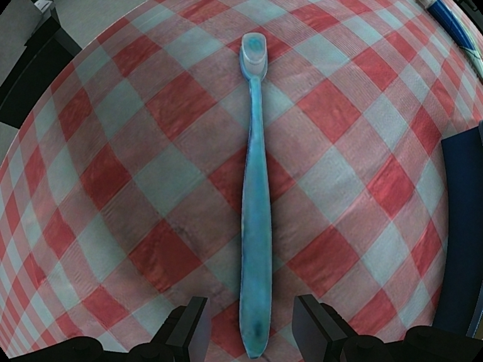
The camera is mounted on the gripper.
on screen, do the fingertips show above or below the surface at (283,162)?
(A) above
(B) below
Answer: B
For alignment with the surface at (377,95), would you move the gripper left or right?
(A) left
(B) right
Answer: B
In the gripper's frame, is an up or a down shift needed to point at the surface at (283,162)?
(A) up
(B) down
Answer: A
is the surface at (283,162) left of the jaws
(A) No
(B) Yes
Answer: A
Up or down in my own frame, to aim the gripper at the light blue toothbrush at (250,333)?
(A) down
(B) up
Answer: A
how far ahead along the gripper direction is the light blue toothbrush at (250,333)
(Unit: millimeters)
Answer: 13 mm
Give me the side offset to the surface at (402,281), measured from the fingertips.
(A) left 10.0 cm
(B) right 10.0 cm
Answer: B
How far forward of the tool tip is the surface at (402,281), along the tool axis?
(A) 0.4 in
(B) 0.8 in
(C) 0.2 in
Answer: B
